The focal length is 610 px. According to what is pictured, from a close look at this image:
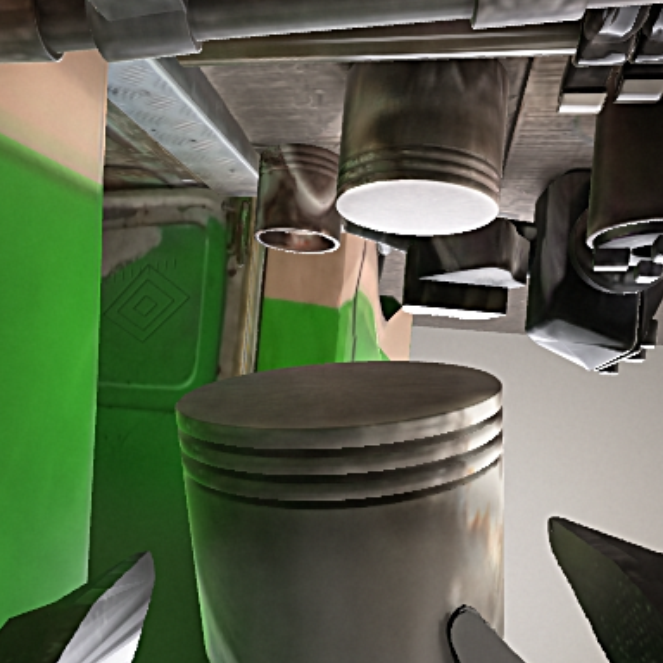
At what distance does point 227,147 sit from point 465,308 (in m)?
0.411

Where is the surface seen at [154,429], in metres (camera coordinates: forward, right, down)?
(0.848, -0.248, 0.139)

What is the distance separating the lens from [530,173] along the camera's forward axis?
404 mm

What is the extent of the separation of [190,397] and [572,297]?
289mm

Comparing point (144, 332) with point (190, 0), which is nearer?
point (190, 0)

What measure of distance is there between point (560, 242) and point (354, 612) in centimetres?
31.8

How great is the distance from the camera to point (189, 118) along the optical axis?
0.640 m

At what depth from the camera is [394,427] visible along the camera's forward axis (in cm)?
11.1

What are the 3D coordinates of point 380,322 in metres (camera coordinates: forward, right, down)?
(1.211, 0.096, -0.014)

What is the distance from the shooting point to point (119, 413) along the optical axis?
0.852 meters

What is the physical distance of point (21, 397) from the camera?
0.217 m

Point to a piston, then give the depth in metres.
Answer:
(358, 534), 0.111 metres

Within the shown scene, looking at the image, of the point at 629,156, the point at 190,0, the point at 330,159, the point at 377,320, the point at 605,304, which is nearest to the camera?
the point at 190,0

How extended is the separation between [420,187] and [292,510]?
19.2 cm

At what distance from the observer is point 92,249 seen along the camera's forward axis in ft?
0.846

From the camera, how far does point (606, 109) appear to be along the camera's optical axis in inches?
11.48

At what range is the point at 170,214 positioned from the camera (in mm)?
875

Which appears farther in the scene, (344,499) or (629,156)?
(629,156)
